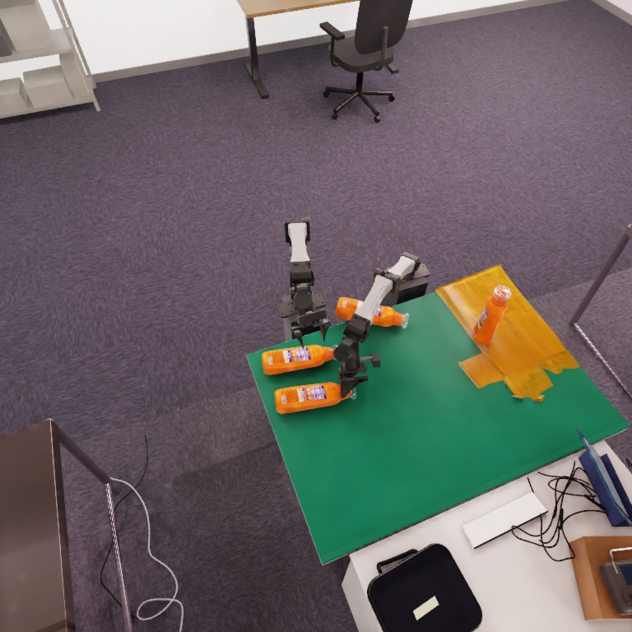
**Question:** Estimate depth: the orange bottle near (281,360). Use feet. Tell me briefly.
**Answer:** Depth: 6 feet.

**Question:** From where this photo was taken, how far away is the carton near (595,598), in feet? Tell me briefly.
**Answer:** Roughly 4 feet from the viewpoint.

**Question:** Guess how far the flat white box near (516,510) is from the lens. Use feet. Tell me briefly.
**Answer:** 5 feet.

**Question:** From this vantage point, how far off is the flat sheet near (521,351), in feet? Tell me briefly.
**Answer:** About 6 feet.

**Question:** Distance from the flat white box near (516,510) to the orange bottle near (281,360), in feet? Answer in a sentence.
**Answer:** It comes to 3 feet.

**Question:** whats closer to the camera the black case near (395,594) or the spot at (123,405)
Answer in a sentence.
**Answer:** I'd say the black case near (395,594).

